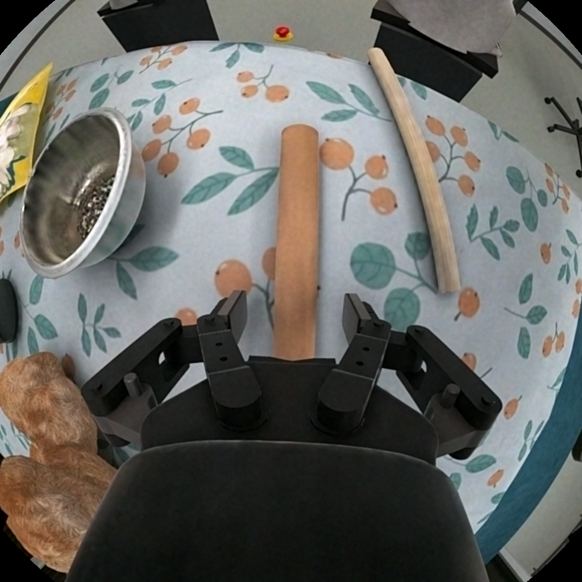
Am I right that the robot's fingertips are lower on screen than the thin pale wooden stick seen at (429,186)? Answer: yes
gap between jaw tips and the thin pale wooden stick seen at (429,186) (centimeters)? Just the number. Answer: 13.2
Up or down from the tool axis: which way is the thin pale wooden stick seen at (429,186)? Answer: up
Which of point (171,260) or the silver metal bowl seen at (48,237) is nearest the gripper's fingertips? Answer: point (171,260)
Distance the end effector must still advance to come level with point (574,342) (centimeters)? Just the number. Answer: 1.1
